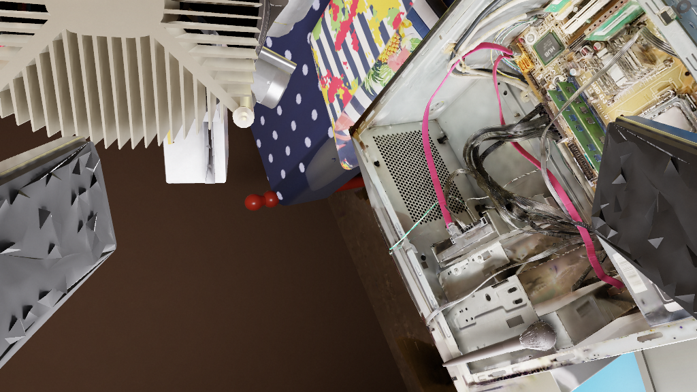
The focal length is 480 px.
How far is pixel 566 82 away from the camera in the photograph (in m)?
0.551

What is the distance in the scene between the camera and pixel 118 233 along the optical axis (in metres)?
1.856

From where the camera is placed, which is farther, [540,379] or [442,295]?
[442,295]

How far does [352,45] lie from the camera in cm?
117.5

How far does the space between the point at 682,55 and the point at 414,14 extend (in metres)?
0.720

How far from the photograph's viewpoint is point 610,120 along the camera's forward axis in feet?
1.755

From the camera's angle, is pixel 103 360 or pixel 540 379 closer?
pixel 540 379

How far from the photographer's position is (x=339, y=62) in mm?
1232

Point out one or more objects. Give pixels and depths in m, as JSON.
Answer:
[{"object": "green expansion card", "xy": [629, 13], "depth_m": 0.471}, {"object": "brush", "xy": [541, 332], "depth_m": 0.458}]

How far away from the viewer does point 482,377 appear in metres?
0.541

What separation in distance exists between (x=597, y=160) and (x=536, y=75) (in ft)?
0.447

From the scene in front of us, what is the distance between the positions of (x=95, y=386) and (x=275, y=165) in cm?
95.7

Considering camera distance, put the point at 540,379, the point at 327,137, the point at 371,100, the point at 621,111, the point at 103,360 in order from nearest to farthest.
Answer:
the point at 540,379, the point at 621,111, the point at 371,100, the point at 327,137, the point at 103,360

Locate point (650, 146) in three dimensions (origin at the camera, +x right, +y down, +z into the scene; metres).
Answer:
(0.048, -0.008, 0.077)

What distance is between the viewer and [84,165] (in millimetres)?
85

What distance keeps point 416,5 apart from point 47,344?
5.140ft

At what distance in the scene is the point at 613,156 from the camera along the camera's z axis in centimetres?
8.7

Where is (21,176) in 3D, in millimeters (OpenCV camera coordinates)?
(-47, -3, 69)
